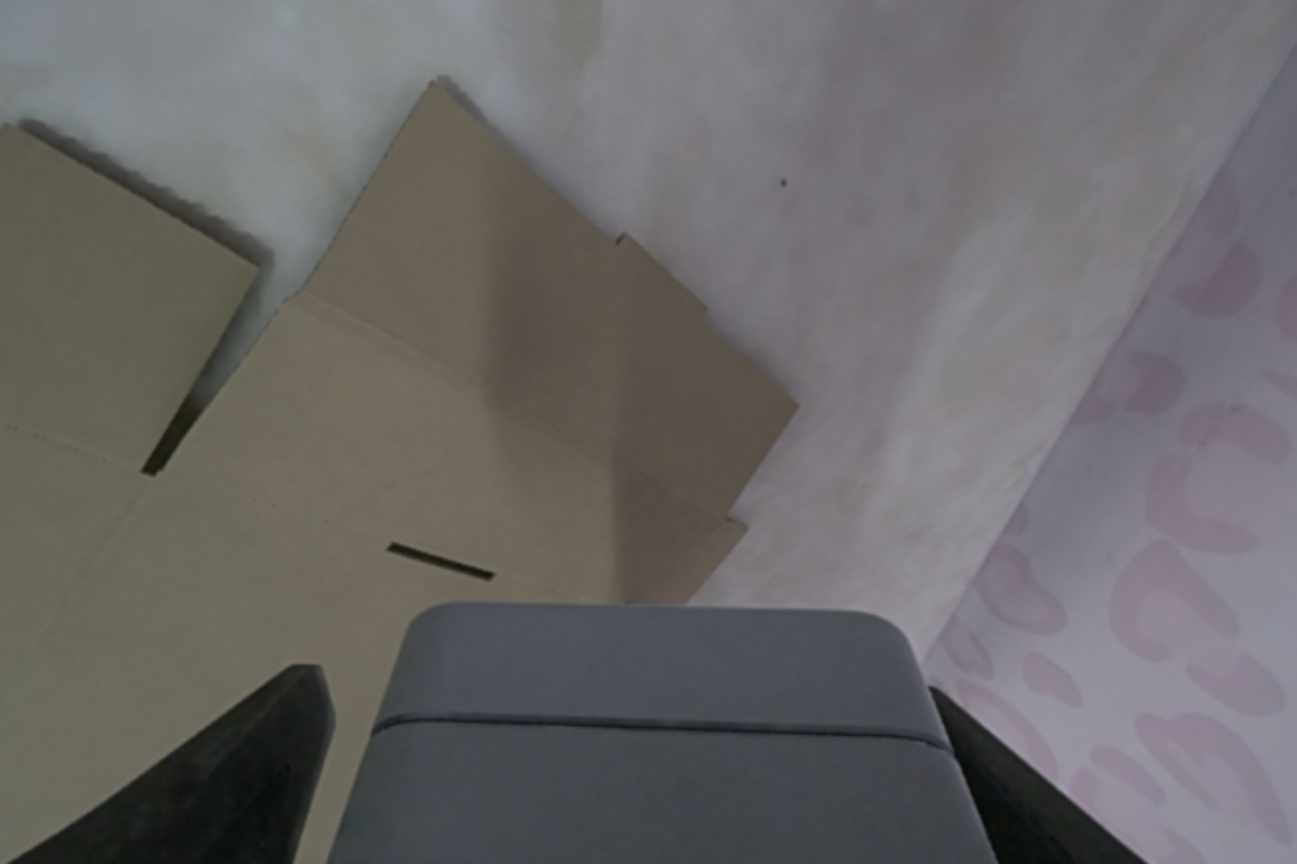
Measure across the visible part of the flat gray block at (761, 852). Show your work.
Real size: about 6.3 cm
Endpoints: (333, 842), (995, 859)
Size in the image = sqrt((995 - 333)^2 + (859 - 842)^2) = 662 px
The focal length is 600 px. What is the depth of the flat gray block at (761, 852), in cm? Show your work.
Depth = focal length * real size / size in the image = 600 * 6.3 / 662 = 5.7 cm
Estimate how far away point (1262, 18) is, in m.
0.184
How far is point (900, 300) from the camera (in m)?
0.200
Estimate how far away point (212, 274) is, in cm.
11.8
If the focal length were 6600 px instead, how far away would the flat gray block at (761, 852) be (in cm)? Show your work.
Depth = focal length * real size / size in the image = 6600 * 6.3 / 662 = 62.8 cm
